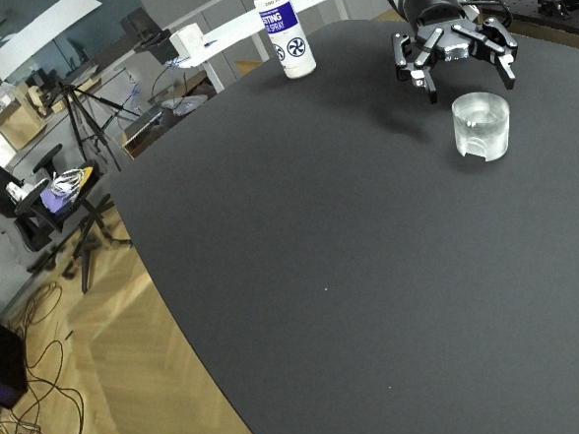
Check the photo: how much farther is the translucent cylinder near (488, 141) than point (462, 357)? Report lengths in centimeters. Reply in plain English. The gap is 8.4cm.
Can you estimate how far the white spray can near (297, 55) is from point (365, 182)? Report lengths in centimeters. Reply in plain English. roughly 33.5cm
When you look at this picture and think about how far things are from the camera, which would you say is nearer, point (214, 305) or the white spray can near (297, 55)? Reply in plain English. Going with point (214, 305).
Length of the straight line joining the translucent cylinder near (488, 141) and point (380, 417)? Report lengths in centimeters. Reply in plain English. It's about 26.4cm.
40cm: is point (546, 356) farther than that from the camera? No.
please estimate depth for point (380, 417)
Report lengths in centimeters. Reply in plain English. It's roughly 20.2cm from the lens.
